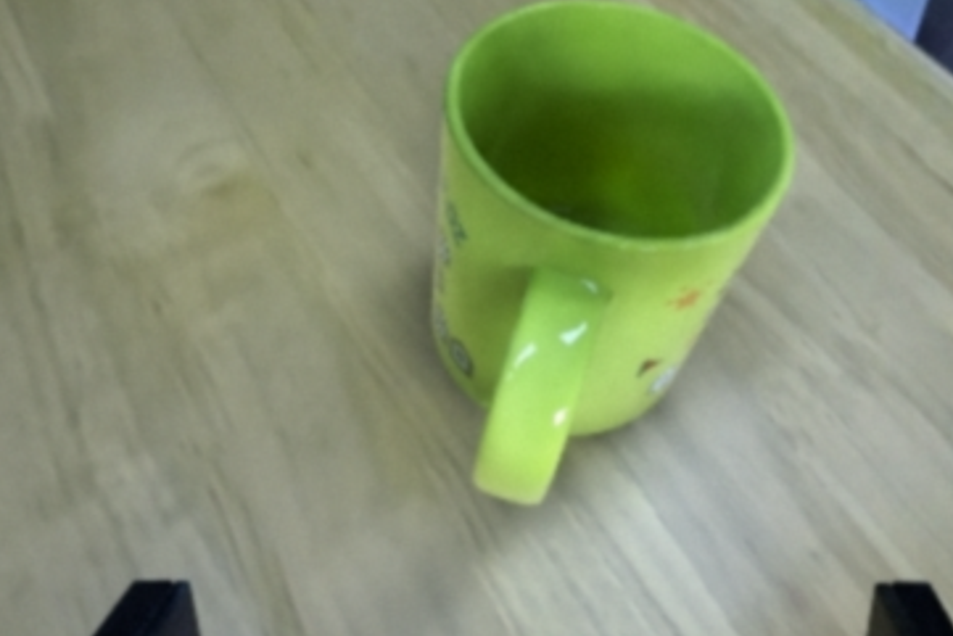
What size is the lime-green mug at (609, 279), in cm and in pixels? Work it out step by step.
True span ~ 12.3 cm
Edge pixels: (601, 432), (626, 3)
Apparent span = sqrt((626 - 601)**2 + (432 - 3)**2) = 430 px
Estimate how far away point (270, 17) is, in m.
0.32
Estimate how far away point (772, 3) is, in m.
0.41
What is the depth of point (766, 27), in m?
0.39
